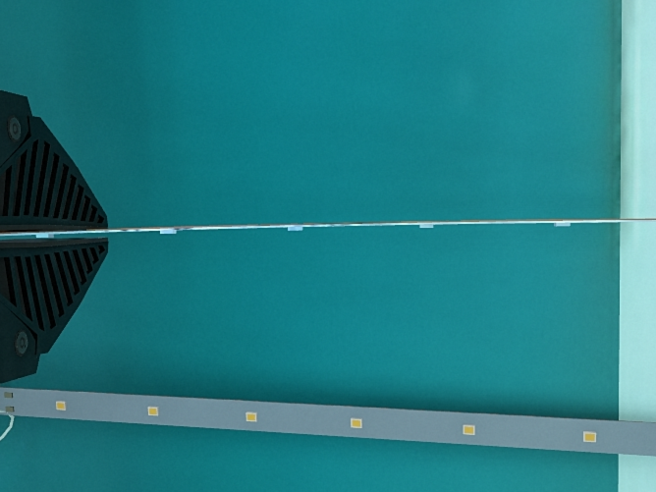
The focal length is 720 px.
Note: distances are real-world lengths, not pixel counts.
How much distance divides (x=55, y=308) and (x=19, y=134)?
42 millimetres

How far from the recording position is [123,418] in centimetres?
24.1

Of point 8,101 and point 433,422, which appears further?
point 433,422

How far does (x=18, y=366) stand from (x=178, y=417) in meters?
0.087

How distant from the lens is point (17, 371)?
15.5cm

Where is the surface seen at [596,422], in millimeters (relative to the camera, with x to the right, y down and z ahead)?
(76, 50, 202)

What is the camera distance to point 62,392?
24.6 cm

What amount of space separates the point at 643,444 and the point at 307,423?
9.8 cm

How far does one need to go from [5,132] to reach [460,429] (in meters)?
0.145

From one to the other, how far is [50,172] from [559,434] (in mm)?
154

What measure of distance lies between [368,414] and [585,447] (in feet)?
0.209

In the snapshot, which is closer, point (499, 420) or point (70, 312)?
point (70, 312)

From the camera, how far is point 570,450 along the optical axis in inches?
8.05

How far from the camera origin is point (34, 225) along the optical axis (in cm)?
16.4

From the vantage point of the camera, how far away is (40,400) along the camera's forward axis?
0.814 feet

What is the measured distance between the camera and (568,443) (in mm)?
204

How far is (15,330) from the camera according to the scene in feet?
0.508

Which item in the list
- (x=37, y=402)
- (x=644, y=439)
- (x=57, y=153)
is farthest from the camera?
(x=37, y=402)

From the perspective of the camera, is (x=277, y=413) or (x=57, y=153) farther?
(x=277, y=413)

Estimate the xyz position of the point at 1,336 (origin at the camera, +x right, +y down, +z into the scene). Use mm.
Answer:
(-67, 18, 150)

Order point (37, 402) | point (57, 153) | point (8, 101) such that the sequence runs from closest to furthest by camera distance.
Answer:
point (8, 101) → point (57, 153) → point (37, 402)

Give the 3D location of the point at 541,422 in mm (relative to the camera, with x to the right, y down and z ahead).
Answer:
(62, 51, 206)

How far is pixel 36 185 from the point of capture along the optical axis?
0.165m
